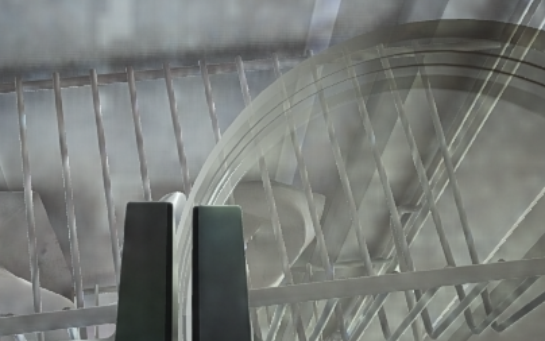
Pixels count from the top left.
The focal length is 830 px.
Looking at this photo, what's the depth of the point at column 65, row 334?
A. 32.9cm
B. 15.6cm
A. 32.9cm
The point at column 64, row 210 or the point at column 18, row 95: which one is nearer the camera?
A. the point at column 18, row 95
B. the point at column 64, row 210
A. the point at column 18, row 95
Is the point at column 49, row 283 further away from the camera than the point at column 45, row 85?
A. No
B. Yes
B. Yes
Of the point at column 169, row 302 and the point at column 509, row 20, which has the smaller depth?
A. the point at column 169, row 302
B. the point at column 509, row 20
A. the point at column 169, row 302
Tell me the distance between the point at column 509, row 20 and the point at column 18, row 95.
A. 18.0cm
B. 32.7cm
A. 18.0cm
